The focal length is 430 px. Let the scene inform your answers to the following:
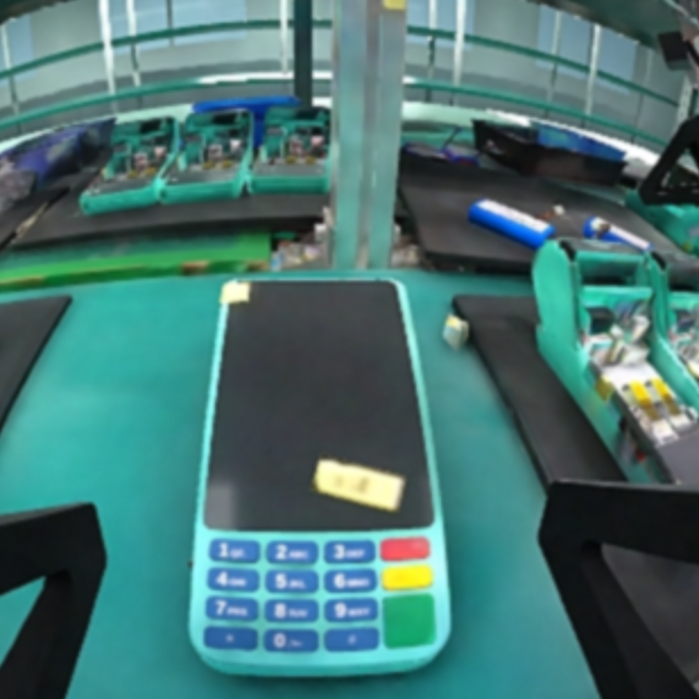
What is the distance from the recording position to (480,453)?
0.18 metres

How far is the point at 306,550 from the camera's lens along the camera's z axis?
0.11 m

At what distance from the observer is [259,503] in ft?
0.38

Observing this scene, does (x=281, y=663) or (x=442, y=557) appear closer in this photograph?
(x=281, y=663)

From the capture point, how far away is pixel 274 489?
11.9cm

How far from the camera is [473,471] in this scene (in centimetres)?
17.4

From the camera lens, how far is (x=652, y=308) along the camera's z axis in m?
0.21

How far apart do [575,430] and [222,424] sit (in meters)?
0.16

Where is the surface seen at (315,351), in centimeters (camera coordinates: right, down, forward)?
(-1.2, 0.1, 15.1)

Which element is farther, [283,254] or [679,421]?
[283,254]

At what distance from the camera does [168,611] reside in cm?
11.5

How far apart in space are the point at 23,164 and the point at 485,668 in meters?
0.72

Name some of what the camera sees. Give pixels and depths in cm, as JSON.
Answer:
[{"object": "teal payment terminal", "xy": [342, 426], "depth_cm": 13.4}]

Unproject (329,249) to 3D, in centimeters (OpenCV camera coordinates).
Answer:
(-1.4, -7.1, 29.7)

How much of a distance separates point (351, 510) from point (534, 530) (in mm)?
87

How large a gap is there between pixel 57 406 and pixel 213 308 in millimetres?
111

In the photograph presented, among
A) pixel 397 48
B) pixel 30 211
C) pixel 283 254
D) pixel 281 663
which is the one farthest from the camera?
pixel 30 211

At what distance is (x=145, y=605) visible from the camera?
0.12 meters
